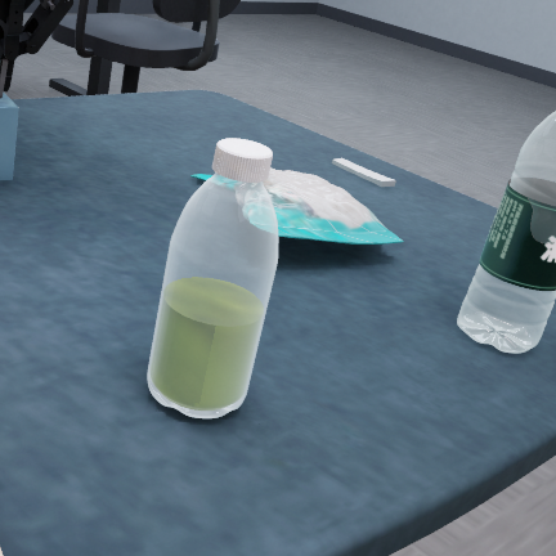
The longest side of the translucent bottle at <200, 304> is approximately 13.8 centimetres.
In camera coordinates, the white strip at <352, 166> has a depth of 99.9 centimetres.
The true width of the translucent bottle at <200, 304> is 5.9 centimetres.
Seen from the camera, the translucent bottle at <200, 304> lies at a depth of 48.4 centimetres.
